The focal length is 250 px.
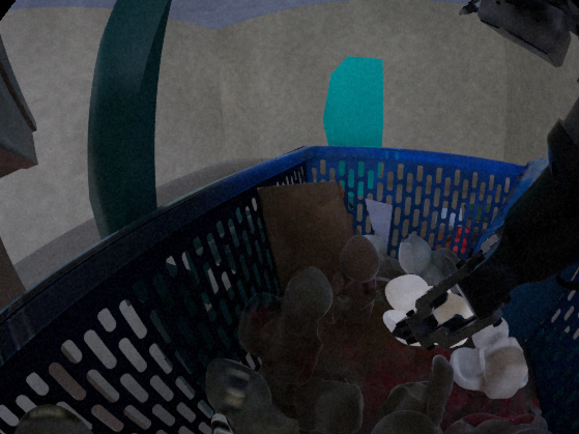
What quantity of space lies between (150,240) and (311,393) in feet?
0.503

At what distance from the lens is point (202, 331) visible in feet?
0.690

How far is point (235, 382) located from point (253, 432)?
1.41 inches

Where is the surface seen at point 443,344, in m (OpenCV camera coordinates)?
(0.090, 0.073, 0.111)

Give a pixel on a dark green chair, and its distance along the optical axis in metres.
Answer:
(112, 185), 0.142 metres

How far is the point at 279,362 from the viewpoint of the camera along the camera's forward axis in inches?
7.14

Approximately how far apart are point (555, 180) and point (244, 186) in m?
0.221

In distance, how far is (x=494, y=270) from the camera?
3.63 inches

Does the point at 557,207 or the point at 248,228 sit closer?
the point at 557,207

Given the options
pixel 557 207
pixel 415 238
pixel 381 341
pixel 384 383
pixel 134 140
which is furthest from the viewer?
pixel 415 238

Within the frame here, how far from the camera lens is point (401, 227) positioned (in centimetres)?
34.3

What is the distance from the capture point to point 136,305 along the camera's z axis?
118 mm

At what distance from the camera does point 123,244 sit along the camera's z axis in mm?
114

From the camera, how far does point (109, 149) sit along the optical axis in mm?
134

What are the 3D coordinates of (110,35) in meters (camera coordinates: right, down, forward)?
(-0.125, -0.128, 0.108)

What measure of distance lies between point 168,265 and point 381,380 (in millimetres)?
236

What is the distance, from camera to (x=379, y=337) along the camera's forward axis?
0.249m

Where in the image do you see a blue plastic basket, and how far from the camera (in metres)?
(71, 306), 0.082 metres

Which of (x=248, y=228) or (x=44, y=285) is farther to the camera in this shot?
(x=248, y=228)
